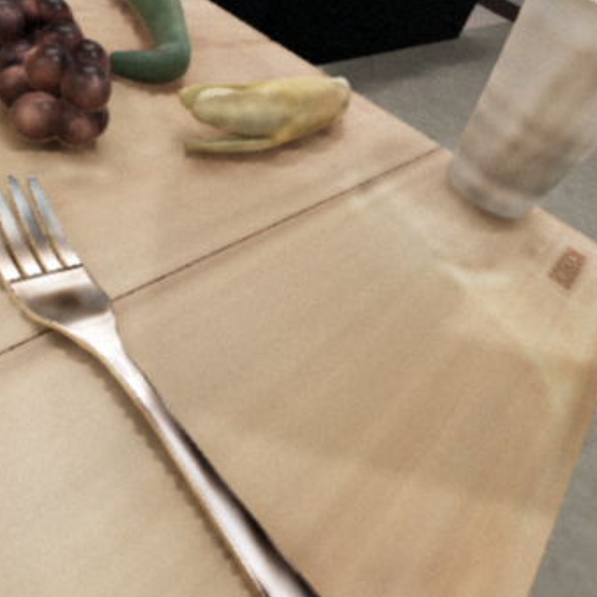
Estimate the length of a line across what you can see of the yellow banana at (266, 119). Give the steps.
Real size ≈ 3.2 cm
Opposite edges: (263, 81), (269, 146)
Size in the image = sqrt((269 - 263)^2 + (146 - 81)^2) = 65 px
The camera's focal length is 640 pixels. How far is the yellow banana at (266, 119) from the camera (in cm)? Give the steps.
Distance from the camera = focal length * real size / size in the image = 640 * 3.2 / 65 = 31.5 cm
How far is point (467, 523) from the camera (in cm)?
18.7
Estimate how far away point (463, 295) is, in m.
0.289
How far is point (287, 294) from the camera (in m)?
0.243
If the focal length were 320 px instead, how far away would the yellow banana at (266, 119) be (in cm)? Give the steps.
Distance from the camera = focal length * real size / size in the image = 320 * 3.2 / 65 = 15.8 cm
